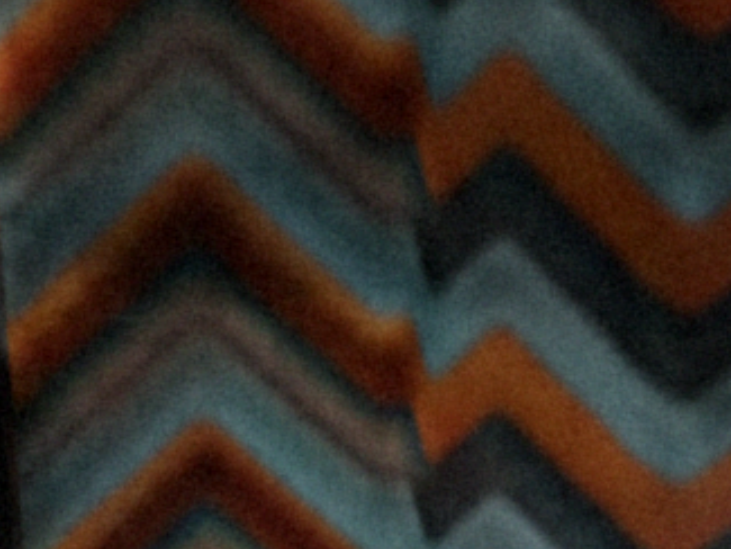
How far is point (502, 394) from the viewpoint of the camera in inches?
5.32

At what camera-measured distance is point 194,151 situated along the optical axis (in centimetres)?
13.1

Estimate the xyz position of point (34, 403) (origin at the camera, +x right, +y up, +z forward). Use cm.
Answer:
(-2.6, -1.0, 14.0)

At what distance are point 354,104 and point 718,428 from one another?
0.126 ft

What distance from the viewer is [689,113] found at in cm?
12.6

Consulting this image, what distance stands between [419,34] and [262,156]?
15 millimetres

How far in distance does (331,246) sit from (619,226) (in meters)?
0.022

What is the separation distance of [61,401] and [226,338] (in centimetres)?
1.5

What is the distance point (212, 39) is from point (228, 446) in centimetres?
3.3

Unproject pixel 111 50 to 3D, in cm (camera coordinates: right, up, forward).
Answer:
(-1.9, 1.7, 12.9)

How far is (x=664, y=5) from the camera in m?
0.124

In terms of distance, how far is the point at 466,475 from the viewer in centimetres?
13.8

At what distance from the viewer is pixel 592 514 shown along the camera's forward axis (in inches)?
5.43

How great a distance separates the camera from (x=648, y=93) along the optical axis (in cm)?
12.6

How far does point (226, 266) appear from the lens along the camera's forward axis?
13.4 cm

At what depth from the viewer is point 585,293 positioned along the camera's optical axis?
0.132 metres

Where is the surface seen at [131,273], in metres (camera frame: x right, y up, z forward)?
(-0.018, 0.000, 0.135)

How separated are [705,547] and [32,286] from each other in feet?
0.189
